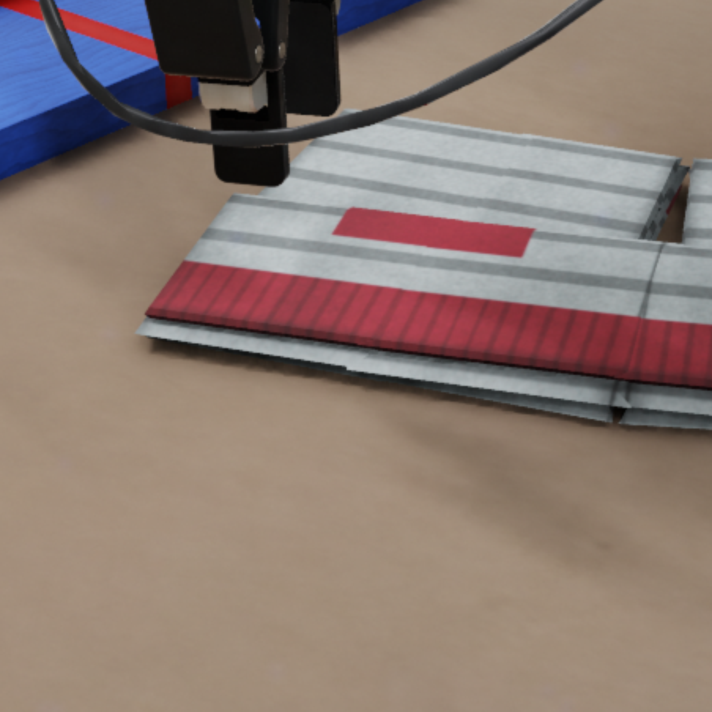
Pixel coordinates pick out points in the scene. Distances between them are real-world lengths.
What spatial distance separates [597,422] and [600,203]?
0.404 feet

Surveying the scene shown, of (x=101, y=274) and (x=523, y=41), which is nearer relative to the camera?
(x=523, y=41)

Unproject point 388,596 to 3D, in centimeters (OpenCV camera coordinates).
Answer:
(0.9, 6.4, 58.8)

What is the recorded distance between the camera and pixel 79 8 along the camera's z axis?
91.5cm

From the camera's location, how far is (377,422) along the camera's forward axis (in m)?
0.67

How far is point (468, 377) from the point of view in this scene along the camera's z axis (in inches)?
26.47

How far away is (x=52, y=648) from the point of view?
0.57 meters

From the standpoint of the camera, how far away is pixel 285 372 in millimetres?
691

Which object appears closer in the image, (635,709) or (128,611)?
(635,709)

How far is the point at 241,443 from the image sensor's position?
2.149ft

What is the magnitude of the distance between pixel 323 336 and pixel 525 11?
322 millimetres

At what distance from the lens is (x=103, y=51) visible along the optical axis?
2.863 feet

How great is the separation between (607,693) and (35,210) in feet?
1.08

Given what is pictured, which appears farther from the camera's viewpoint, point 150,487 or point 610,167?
point 610,167

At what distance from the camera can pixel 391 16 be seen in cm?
95.9

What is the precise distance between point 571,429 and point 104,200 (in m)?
0.22

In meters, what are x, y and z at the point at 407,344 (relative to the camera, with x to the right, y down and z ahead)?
(0.016, -0.004, 0.679)
